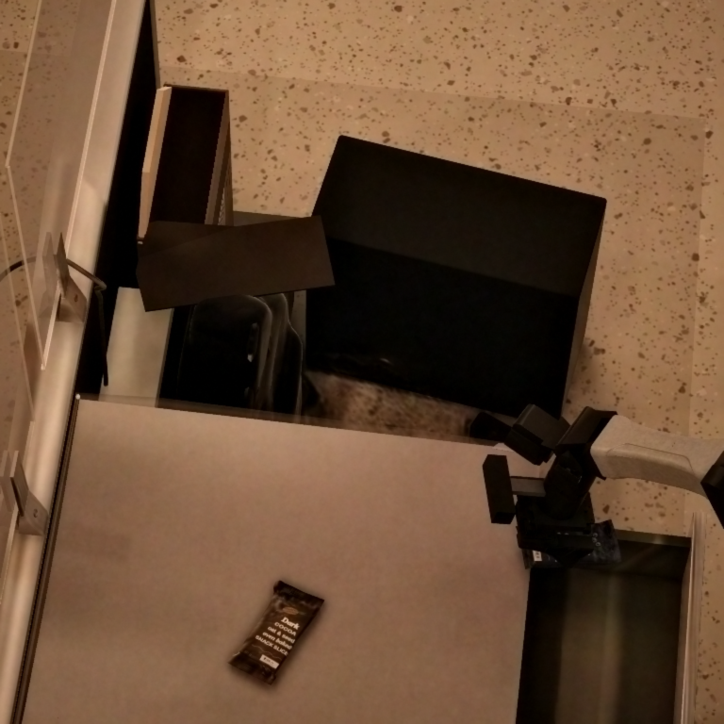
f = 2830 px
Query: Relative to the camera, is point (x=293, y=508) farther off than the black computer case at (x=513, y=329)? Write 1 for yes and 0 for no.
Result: 0
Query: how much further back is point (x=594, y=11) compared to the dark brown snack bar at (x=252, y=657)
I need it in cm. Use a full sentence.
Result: The camera's distance to point (x=594, y=11) is greater than its distance to the dark brown snack bar at (x=252, y=657) by 165 centimetres.
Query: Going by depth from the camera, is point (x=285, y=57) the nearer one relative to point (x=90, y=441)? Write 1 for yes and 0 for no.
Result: 0
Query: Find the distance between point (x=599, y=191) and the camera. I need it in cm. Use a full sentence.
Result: Point (x=599, y=191) is at a depth of 509 centimetres.
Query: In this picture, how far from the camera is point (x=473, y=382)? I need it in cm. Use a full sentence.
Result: Point (x=473, y=382) is at a depth of 478 centimetres.
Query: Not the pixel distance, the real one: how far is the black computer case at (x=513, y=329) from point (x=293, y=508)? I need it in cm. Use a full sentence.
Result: In the real scene, the black computer case at (x=513, y=329) and point (x=293, y=508) are separated by 93 centimetres, point to point.
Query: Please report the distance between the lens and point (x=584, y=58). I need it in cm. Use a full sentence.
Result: The distance from the camera to point (x=584, y=58) is 524 centimetres.
